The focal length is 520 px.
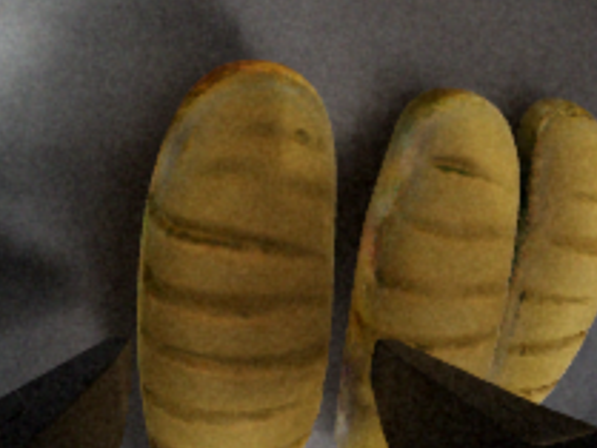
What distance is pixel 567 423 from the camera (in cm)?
6.4

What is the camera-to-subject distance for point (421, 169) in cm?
13.0

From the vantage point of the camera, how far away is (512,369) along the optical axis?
0.578 ft

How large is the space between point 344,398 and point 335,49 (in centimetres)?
10.2

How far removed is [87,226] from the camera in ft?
0.38

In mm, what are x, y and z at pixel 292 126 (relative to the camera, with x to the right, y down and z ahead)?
(-1, -19, 100)

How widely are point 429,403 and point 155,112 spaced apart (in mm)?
87

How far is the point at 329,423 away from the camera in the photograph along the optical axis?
17.0 cm

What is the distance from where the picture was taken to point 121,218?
118 millimetres

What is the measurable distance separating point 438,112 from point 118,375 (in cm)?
10.0

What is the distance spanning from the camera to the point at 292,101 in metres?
0.10

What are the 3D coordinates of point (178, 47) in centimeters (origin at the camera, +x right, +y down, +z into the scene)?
(-2.7, -4.2, 11.5)

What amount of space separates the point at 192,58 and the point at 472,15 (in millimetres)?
97

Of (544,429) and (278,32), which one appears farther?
(278,32)

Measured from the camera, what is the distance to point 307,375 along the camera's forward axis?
10.9 centimetres

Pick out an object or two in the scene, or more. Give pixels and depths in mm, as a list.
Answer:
- pastry [215,232]: 97 mm

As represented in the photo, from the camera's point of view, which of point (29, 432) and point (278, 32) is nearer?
point (29, 432)
